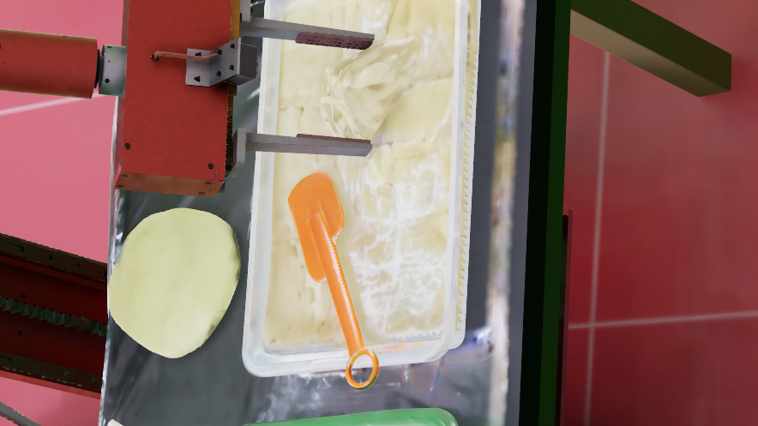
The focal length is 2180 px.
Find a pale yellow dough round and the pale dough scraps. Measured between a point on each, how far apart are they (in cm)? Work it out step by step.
Pale yellow dough round: pixel (195, 274), depth: about 170.1 cm
Pale dough scraps: pixel (370, 81), depth: about 157.3 cm
Difference in the image plane: about 19.7 cm
Depth difference = 170.1 - 157.3 = 12.8 cm
Straight-line distance = sqrt(difference in the image plane^2 + depth difference^2) = sqrt(19.7^2 + 12.8^2) = 23.5 cm
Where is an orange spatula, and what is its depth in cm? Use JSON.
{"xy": [323, 262], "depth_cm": 157.0}
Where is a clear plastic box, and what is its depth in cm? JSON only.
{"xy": [418, 350], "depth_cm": 149.9}
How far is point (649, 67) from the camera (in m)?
2.36
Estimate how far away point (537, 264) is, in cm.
150.8
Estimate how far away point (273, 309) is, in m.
1.61
